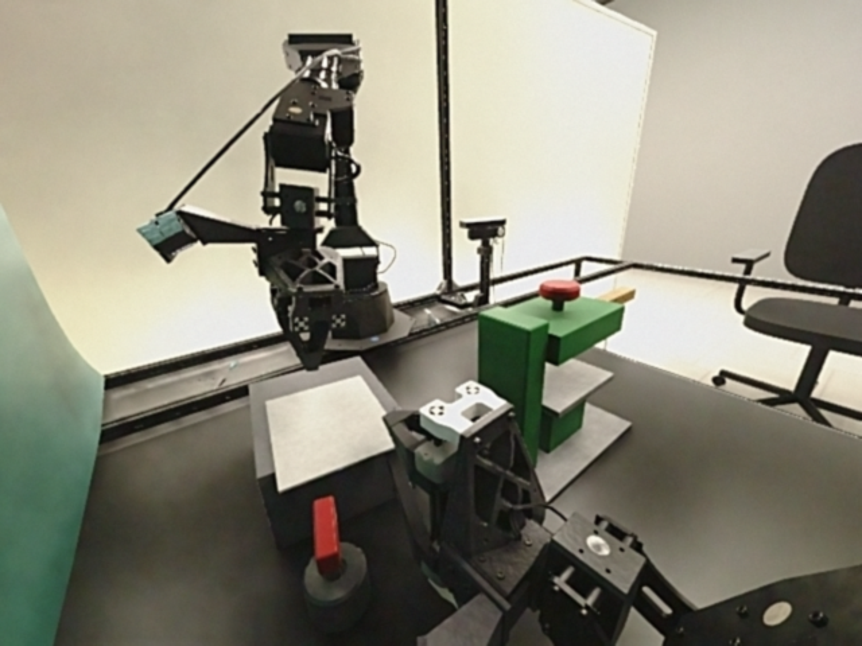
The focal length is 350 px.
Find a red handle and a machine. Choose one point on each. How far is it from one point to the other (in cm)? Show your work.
Red handle: at (326, 564), depth ≈ 20.8 cm
Machine: at (509, 366), depth ≈ 30.6 cm
Gap in the image plane ≈ 17.0 cm
Depth gap = 30.6 − 20.8 = 9.8 cm
Straight-line distance = √(gap in the image plane² + depth gap²) = √(17.0² + 9.8²) = 19.6 cm
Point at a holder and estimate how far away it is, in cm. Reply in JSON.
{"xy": [336, 611], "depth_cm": 22.7}
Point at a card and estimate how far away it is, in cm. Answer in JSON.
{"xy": [313, 420], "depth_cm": 32.1}
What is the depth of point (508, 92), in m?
1.173
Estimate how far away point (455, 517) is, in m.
0.182
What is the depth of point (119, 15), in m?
0.614
